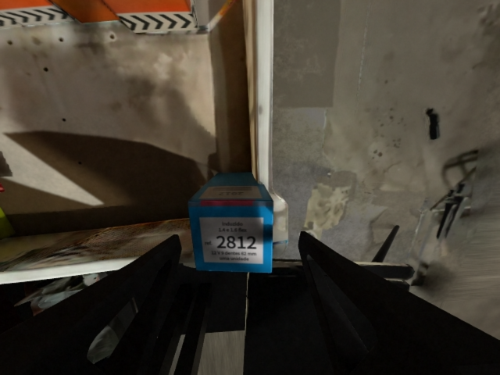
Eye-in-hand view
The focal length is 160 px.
**How far off are the gripper fingertips from the blue box at pixel x=222, y=223?**
Approximately 1.9 cm.

**Is the point at x=212, y=137 within a radius of 8 cm around the gripper fingertips? (Y/N)**
N

**Must the jaws be moved left so they line up with the point at x=206, y=141? (Y/N)**
Y

**I need to line up with the point at x=187, y=130. How far sideways?**
I'd say 7.3 cm left.

**The point at x=187, y=130 - up or down from the tool axis in the wrist image?**
Should be up.

